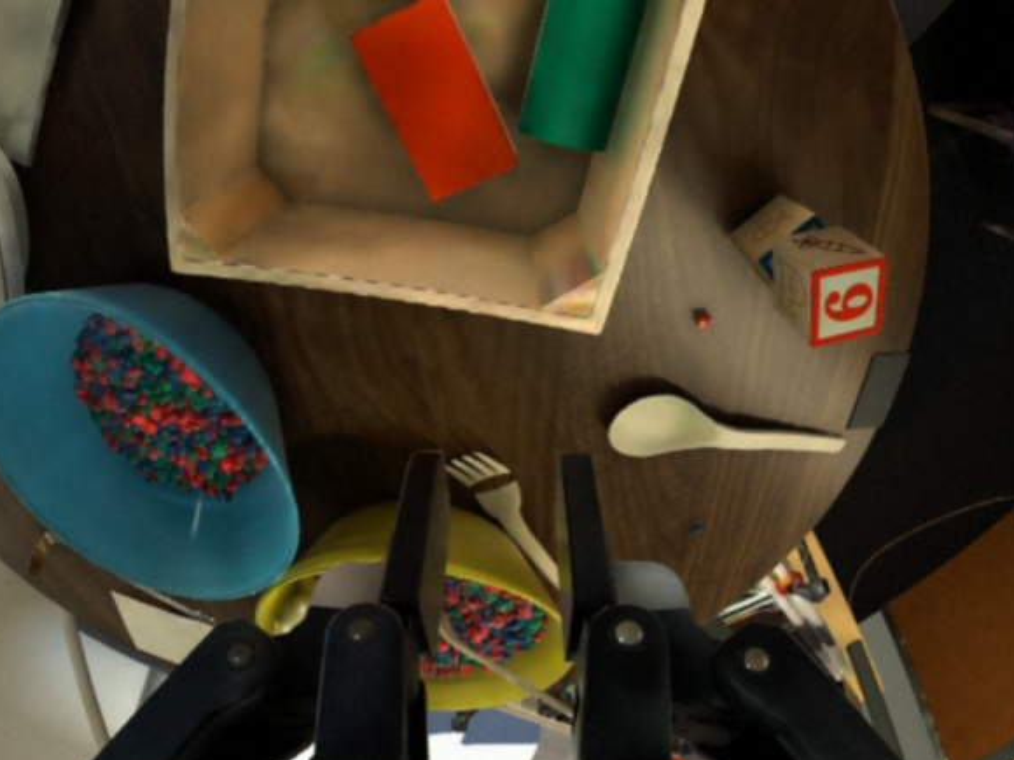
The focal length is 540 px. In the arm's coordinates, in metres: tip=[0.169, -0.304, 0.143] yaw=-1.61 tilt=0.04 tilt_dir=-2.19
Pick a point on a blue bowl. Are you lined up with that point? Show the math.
Blue bowl: at (77, 467)
Spot straight below the gripper: (501, 267)
Error right in the picture ~ -0.232 m
Error up in the picture ~ -0.076 m
Picture right, in the arm's axes = (cos(yaw), sin(yaw)) = (cos(-1.61), sin(-1.61)) = (-0.039, -0.999)
Picture up, in the arm's axes = (-sin(yaw), cos(yaw)) = (0.999, -0.039)
Move = error right * picture right + error up * picture up = -0.232 * (-0.039, -0.999) + (-0.076) * (0.999, -0.039) = (-0.067, 0.235) m
Goal = tip + move = (0.169, -0.304) + (-0.067, 0.235) = (0.102, -0.069) m
Distance to move = sqrt((-0.067)**2 + 0.235**2) = 0.244 m
Lined up (within 0.02 m)? 0.244 >= 0.02, so no
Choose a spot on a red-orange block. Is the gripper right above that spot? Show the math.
Red-orange block: at (457, 149)
Spot straight below the gripper: (501, 267)
Error right in the picture ~ -0.012 m
Error up in the picture ~ 0.054 m
Picture right, in the arm's axes = (cos(yaw), sin(yaw)) = (cos(-1.61), sin(-1.61)) = (-0.039, -0.999)
Picture up, in the arm's axes = (-sin(yaw), cos(yaw)) = (0.999, -0.039)
Move = error right * picture right + error up * picture up = -0.012 * (-0.039, -0.999) + 0.054 * (0.999, -0.039) = (0.054, 0.010) m
Goal = tip + move = (0.169, -0.304) + (0.054, 0.010) = (0.223, -0.294) m
Distance to move = sqrt(0.054**2 + 0.010**2) = 0.055 m
Lined up (within 0.02 m)? 0.055 >= 0.02, so no
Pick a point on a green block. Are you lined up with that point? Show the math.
Green block: at (588, 81)
Spot straight below the gripper: (501, 267)
Error right in the picture ~ 0.026 m
Error up in the picture ~ 0.075 m
Picture right, in the arm's axes = (cos(yaw), sin(yaw)) = (cos(-1.61), sin(-1.61)) = (-0.039, -0.999)
Picture up, in the arm's axes = (-sin(yaw), cos(yaw)) = (0.999, -0.039)
Move = error right * picture right + error up * picture up = 0.026 * (-0.039, -0.999) + 0.075 * (0.999, -0.039) = (0.074, -0.029) m
Goal = tip + move = (0.169, -0.304) + (0.074, -0.029) = (0.243, -0.333) m
Distance to move = sqrt(0.074**2 + (-0.029)**2) = 0.079 m
Lined up (within 0.02 m)? 0.079 >= 0.02, so no
